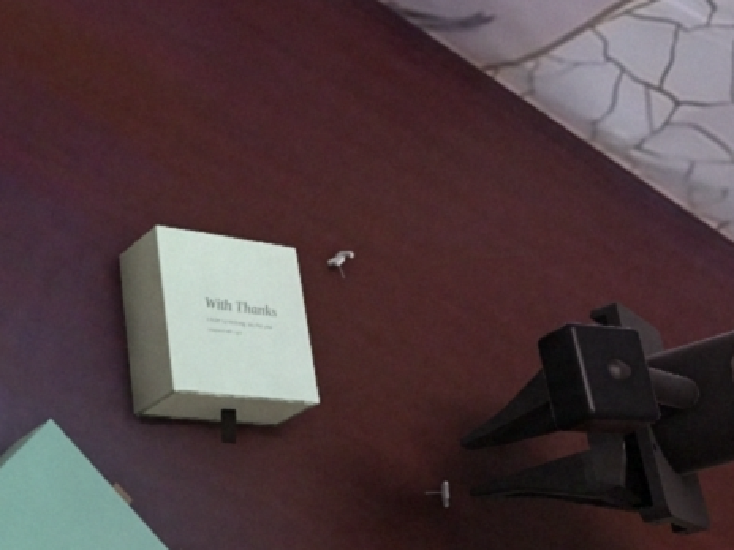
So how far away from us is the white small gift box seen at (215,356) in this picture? Approximately 62.1 centimetres.
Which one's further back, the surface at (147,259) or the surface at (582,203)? The surface at (582,203).
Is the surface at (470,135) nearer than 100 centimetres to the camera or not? Yes.
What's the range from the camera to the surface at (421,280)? Approximately 78.0 centimetres.
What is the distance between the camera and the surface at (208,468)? Approximately 63.8 centimetres.
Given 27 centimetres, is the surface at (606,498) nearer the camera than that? No.
